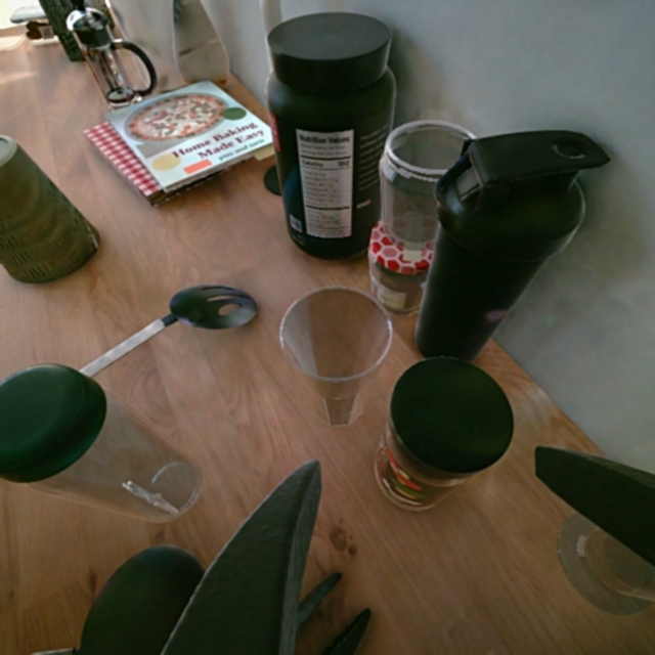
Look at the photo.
line length the spot at (x=441, y=281) to the black slotted spoon at pixel (x=197, y=306): 25 centimeters
the spot at (x=137, y=0) to the spot at (x=44, y=411) straight line: 82 centimeters
farther from camera (the black slotted spoon at pixel (x=197, y=306) vs the spot at (x=441, y=281)): The black slotted spoon at pixel (x=197, y=306)
the spot at (x=44, y=411) z-depth: 18 centimeters
farther of the spot at (x=253, y=298) and the spot at (x=137, y=0): The spot at (x=137, y=0)
depth difference (the spot at (x=203, y=324) farther than the spot at (x=407, y=415)): 18 centimeters
the spot at (x=141, y=112) to the spot at (x=407, y=415) straight line: 75 centimeters
the spot at (x=141, y=112) depth: 67 centimeters
